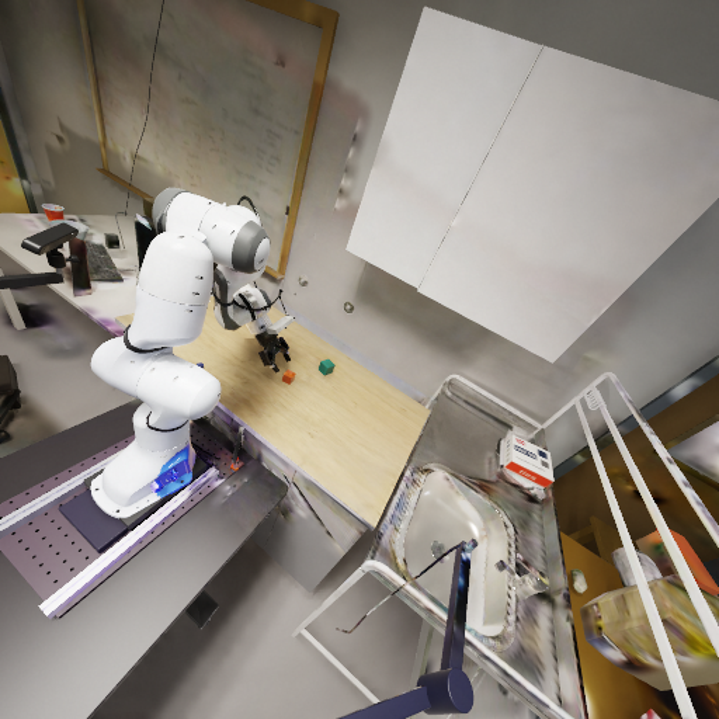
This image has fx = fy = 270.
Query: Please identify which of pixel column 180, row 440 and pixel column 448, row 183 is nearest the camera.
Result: pixel column 180, row 440
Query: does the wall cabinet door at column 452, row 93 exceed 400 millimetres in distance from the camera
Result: yes
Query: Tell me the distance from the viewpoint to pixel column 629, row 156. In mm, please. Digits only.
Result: 761
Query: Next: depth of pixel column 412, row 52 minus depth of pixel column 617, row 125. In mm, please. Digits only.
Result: 122
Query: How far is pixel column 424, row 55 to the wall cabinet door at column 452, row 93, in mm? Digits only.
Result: 146
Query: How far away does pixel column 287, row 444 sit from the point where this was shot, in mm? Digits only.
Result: 902
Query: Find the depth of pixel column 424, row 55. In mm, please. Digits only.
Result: 861
